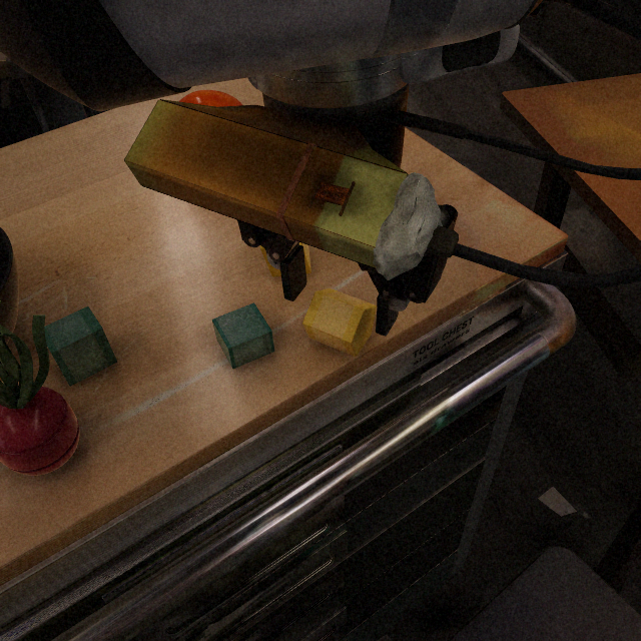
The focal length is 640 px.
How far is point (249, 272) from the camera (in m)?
0.530
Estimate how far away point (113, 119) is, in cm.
70.3
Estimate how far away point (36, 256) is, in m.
0.555
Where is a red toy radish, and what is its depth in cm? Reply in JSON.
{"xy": [49, 431], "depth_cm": 38.3}
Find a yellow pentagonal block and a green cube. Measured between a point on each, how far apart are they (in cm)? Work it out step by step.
Yellow pentagonal block: pixel (334, 311), depth ~ 45.0 cm
Green cube: pixel (76, 351), depth ~ 44.1 cm
Difference in the image plane ~ 18.0 cm
Depth difference = 45.0 - 44.1 = 0.9 cm
Straight-line distance = sqrt(difference in the image plane**2 + depth difference**2) = sqrt(18.0**2 + 0.9**2) = 18.0 cm
